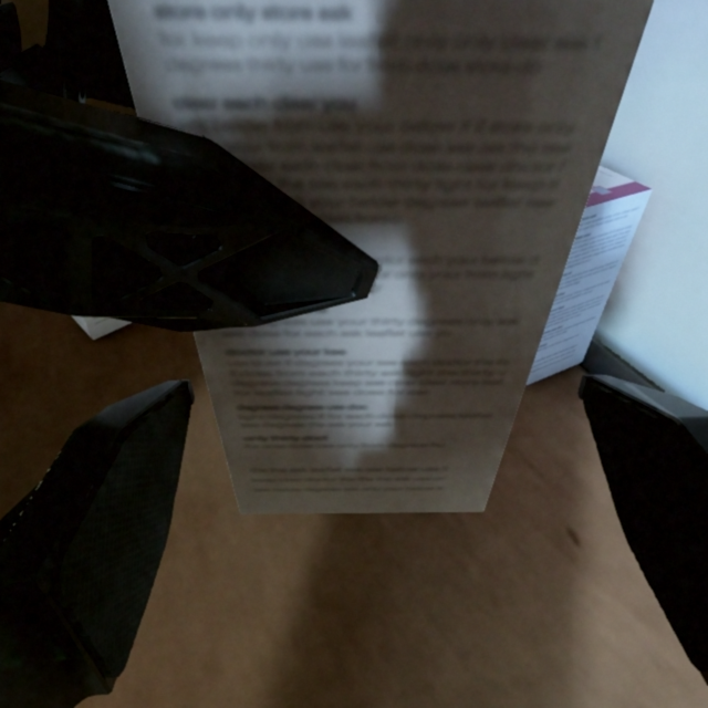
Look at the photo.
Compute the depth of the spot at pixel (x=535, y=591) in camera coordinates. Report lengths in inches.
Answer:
Roughly 8.3in.
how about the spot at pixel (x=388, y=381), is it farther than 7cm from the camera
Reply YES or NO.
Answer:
YES
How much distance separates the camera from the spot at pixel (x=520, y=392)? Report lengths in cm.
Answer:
Estimated at 10.0cm.
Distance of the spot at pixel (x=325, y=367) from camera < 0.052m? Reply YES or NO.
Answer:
NO
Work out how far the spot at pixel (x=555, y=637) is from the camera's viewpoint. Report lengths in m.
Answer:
I'd say 0.197m.
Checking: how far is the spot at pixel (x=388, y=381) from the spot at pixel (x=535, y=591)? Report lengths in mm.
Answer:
roughly 162mm
